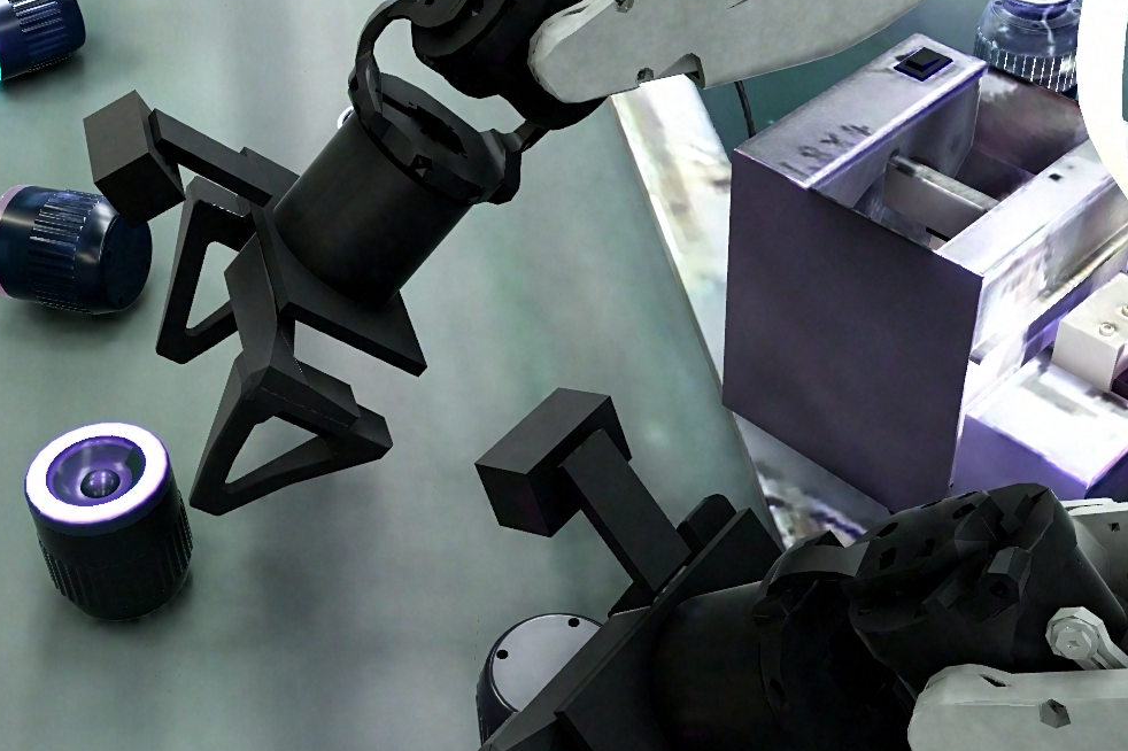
Can the hand, opened 3.9 inches, get around the black round loudspeaker near column 134, row 532? (yes/no)

yes

What depth does the camera see the black round loudspeaker near column 134, row 532 at? Round it.

26 inches

How far would I have to move to get from the black round loudspeaker near column 134, row 532 to the black ribbed cylinder near column 36, row 22 in a straight line? Round it.

17 inches

Can you tell how far the black ribbed cylinder near column 36, row 22 is from the camera? Round it.

39 inches

